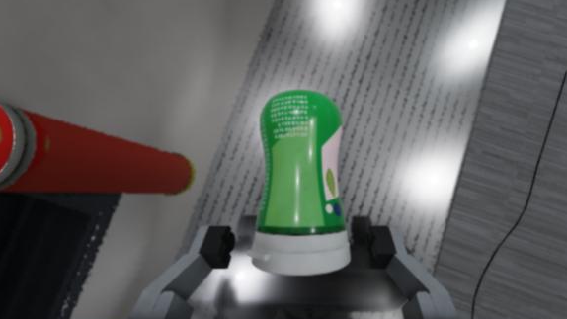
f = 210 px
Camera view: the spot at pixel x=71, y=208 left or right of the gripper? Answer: left
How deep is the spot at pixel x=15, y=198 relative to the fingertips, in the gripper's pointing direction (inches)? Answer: 1.2 inches
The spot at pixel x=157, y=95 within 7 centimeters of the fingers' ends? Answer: no
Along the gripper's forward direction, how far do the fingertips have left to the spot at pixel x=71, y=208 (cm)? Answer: 2.5 centimeters
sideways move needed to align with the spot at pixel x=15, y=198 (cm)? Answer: 20.4 centimeters left
